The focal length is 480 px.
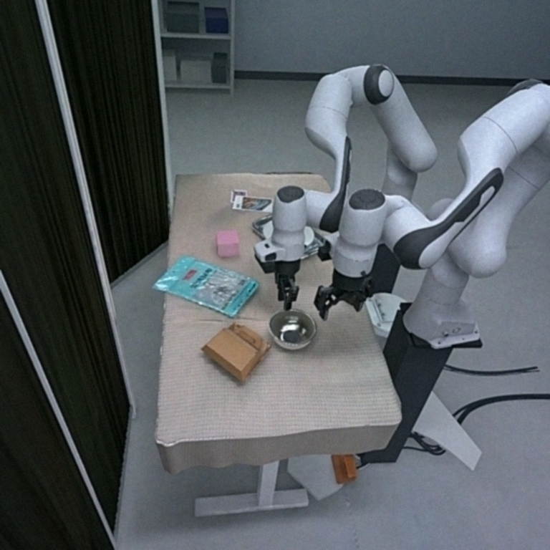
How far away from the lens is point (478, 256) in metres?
1.125

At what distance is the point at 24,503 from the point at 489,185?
3.076 feet

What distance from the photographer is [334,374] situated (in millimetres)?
1298

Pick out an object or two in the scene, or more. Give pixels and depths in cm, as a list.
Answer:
- pink cube (230,248): 160.7 cm
- orange block (346,470): 180.8 cm
- teal plastic package (195,284): 148.5 cm
- brown cardboard box (233,354): 124.2 cm
- small steel bowl (299,322): 140.5 cm
- printed card (251,203): 187.0 cm

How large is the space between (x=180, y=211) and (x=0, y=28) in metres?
1.034

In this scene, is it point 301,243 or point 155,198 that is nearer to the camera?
point 301,243

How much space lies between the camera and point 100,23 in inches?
68.75

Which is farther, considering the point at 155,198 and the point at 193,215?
the point at 155,198

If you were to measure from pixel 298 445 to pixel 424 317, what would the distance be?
500 millimetres

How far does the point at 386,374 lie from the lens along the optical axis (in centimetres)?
131.2

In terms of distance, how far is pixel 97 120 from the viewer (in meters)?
1.913

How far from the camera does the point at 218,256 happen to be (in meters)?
1.620

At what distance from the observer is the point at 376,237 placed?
96.9cm

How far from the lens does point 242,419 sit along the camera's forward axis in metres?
1.180

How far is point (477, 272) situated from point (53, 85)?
3.454ft

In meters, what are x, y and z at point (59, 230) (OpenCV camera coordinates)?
(-0.477, -0.099, 1.063)

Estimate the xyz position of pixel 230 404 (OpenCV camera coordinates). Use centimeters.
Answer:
(-11.3, 32.7, 120.7)

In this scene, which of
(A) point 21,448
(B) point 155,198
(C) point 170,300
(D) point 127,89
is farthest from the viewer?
(B) point 155,198
